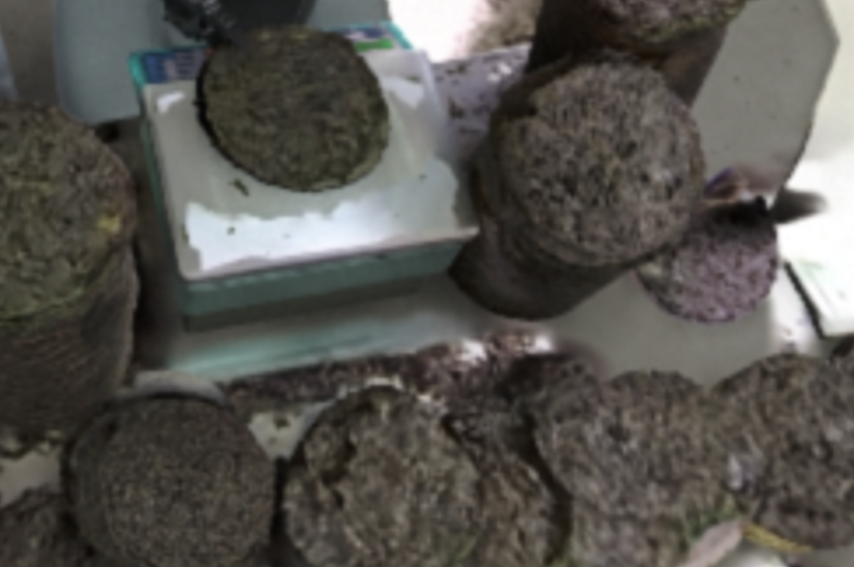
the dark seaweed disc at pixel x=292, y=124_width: 0.7 ft
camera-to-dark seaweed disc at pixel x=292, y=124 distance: 4.8 ft
